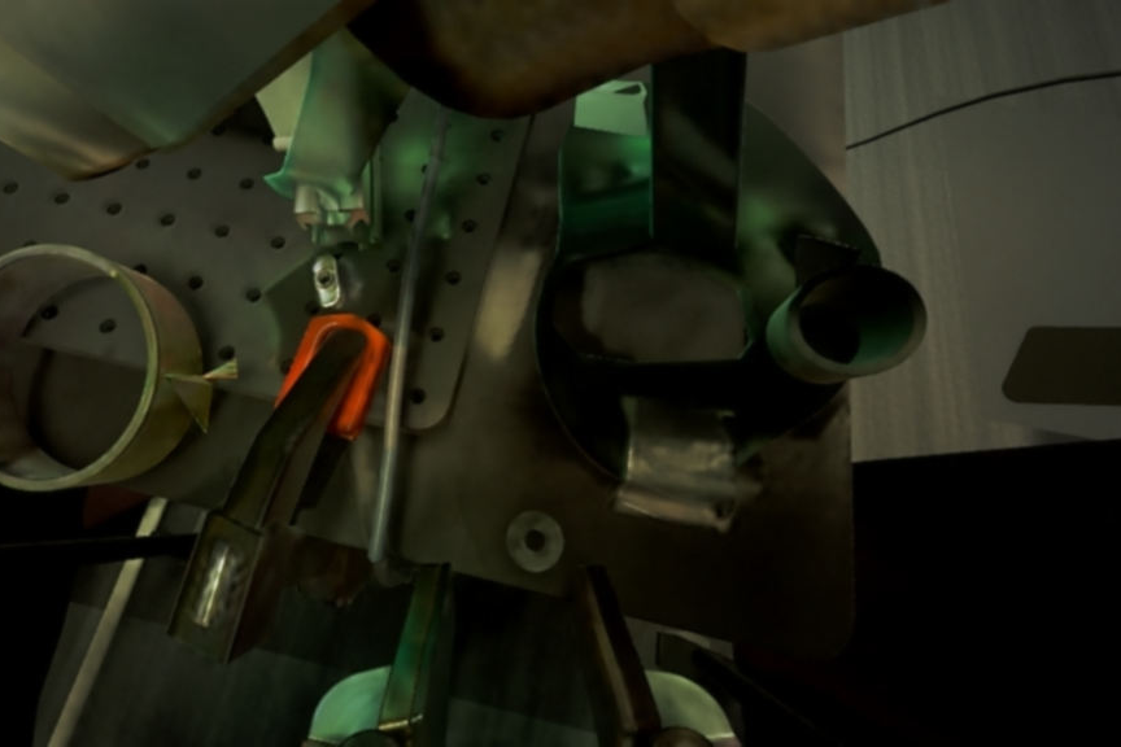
narrower than 0.03 m, the washer at (x=544, y=560)? (yes/no) Yes.
